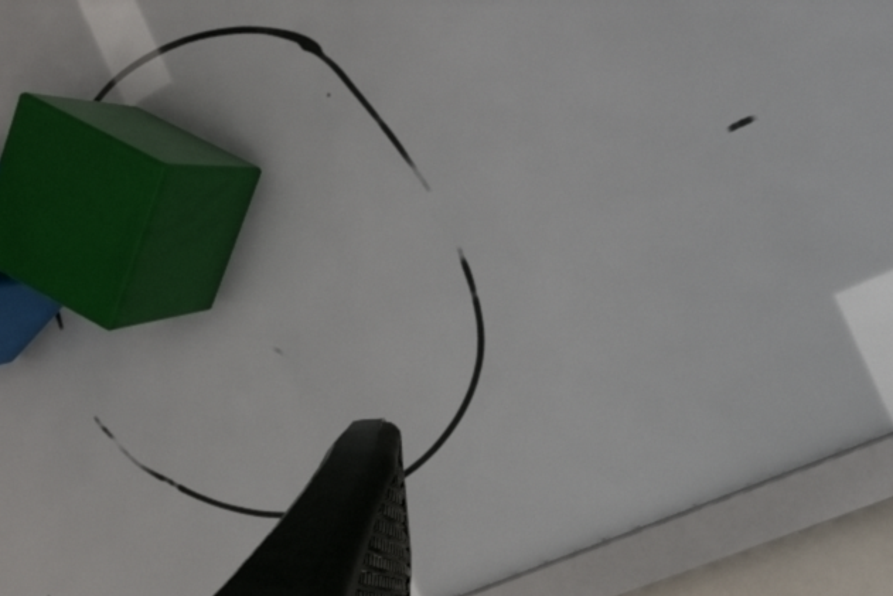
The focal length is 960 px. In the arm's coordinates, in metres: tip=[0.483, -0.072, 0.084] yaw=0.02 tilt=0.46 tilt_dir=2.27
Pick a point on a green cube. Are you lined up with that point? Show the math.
Green cube: at (84, 242)
Going straight down, the gripper lands at: (799, 311)
Offset right in the picture ≈ -0.180 m
Offset up in the picture ≈ 0.025 m
Picture right, in the arm's axes = (cos(yaw), sin(yaw)) = (cos(0.02), sin(0.02)) = (1.000, 0.020)
Picture up, in the arm's axes = (-sin(yaw), cos(yaw)) = (-0.020, 1.000)
Move = offset right · picture right + offset up · picture up = -0.180 · (1.000, 0.020) + 0.025 · (-0.020, 1.000) = (-0.180, 0.021) m
New position = tip + move = (0.483, -0.072) + (-0.180, 0.021) = (0.303, -0.051) m
Length of the move = √((-0.180)² + 0.021²) = 0.181 m
Lined up (within 0.02 m)? 0.181 ≥ 0.02, so no
